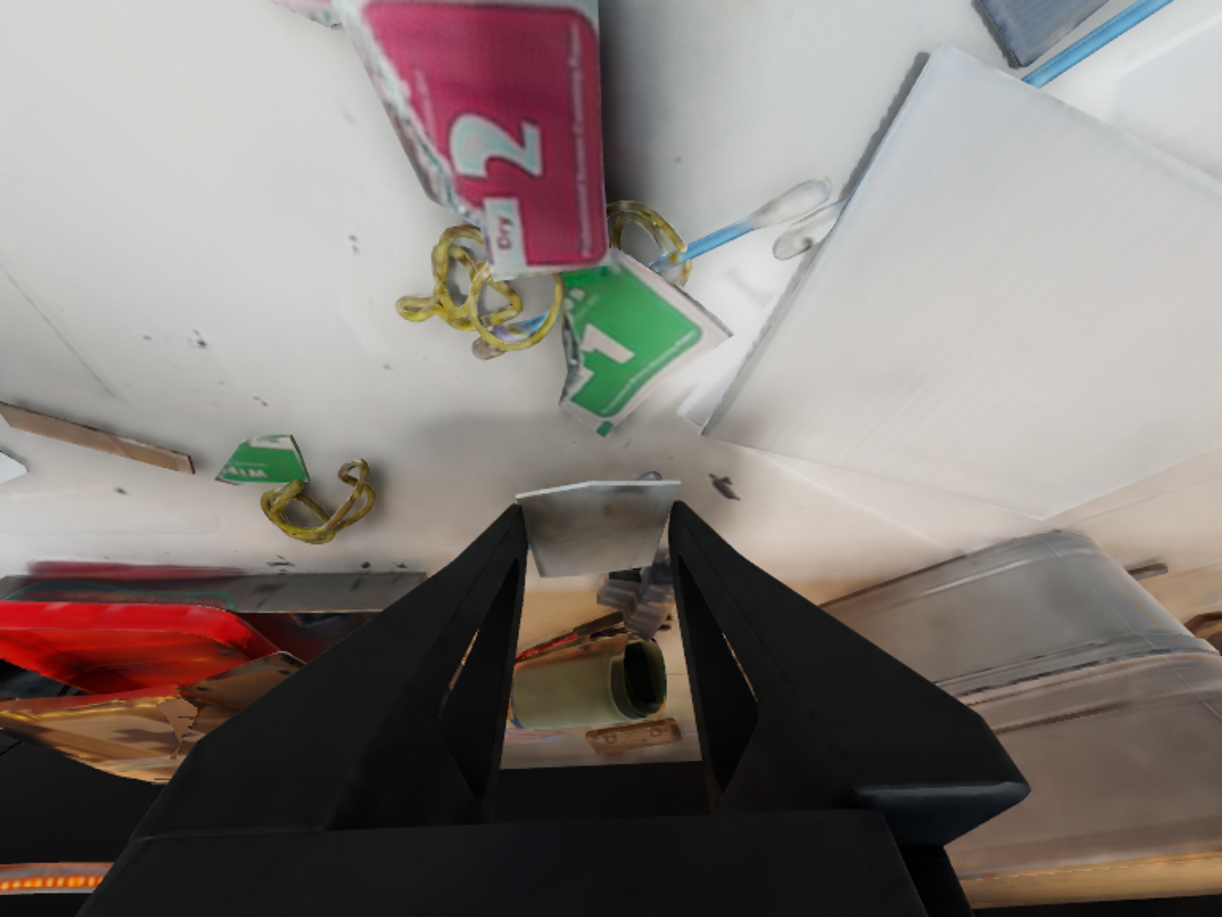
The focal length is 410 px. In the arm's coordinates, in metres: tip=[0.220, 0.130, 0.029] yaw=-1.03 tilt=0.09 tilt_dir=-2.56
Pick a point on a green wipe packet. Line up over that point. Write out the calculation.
Green wipe packet: at (630, 327)
Going straight down, the gripper lands at: (597, 478)
Gap right in the image ≈ 0.008 m
Gap up in the image ≈ 0.051 m
Image right, in the arm's axes = (cos(yaw), sin(yaw)) = (cos(-1.03), sin(-1.03)) = (0.515, -0.857)
Image up, in the arm's axes = (-sin(yaw), cos(yaw)) = (0.857, 0.515)
Move = gap right * image right + gap up * image up = 0.008 * (0.515, -0.857) + 0.051 * (0.857, 0.515) = (0.048, 0.019) m
Goal = tip + move = (0.220, 0.130) + (0.048, 0.019) = (0.268, 0.149) m
Distance to move = sqrt(0.048^2 + 0.019^2) = 0.052 m
Lined up before the move (within 0.02 m)? 0.052 >= 0.02, so no
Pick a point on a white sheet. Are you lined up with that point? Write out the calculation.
White sheet: at (1050, 333)
Going straight down, the gripper lands at: (597, 478)
Gap right in the image ≈ 0.110 m
Gap up in the image ≈ 0.048 m
Image right, in the arm's axes = (cos(yaw), sin(yaw)) = (cos(-1.03), sin(-1.03)) = (0.515, -0.857)
Image up, in the arm's axes = (-sin(yaw), cos(yaw)) = (0.857, 0.515)
Move = gap right * image right + gap up * image up = 0.110 * (0.515, -0.857) + 0.048 * (0.857, 0.515) = (0.098, -0.070) m
Goal = tip + move = (0.220, 0.130) + (0.098, -0.070) = (0.318, 0.060) m
Distance to move = sqrt(0.098^2 + (-0.070)^2) = 0.120 m
Lined up (within 0.02 m)? 0.120 >= 0.02, so no
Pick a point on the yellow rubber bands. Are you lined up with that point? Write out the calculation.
Yellow rubber bands: at (331, 527)
Going straight down, the gripper lands at: (597, 478)
Gap right in the image ≈ -0.085 m
Gap up in the image ≈ -0.014 m
Image right, in the arm's axes = (cos(yaw), sin(yaw)) = (cos(-1.03), sin(-1.03)) = (0.515, -0.857)
Image up, in the arm's axes = (-sin(yaw), cos(yaw)) = (0.857, 0.515)
Move = gap right * image right + gap up * image up = -0.085 * (0.515, -0.857) + (-0.014) * (0.857, 0.515) = (-0.056, 0.066) m
Goal = tip + move = (0.220, 0.130) + (-0.056, 0.066) = (0.164, 0.196) m
Distance to move = sqrt((-0.056)^2 + 0.066^2) = 0.087 m
Lined up (within 0.02 m)? 0.087 >= 0.02, so no
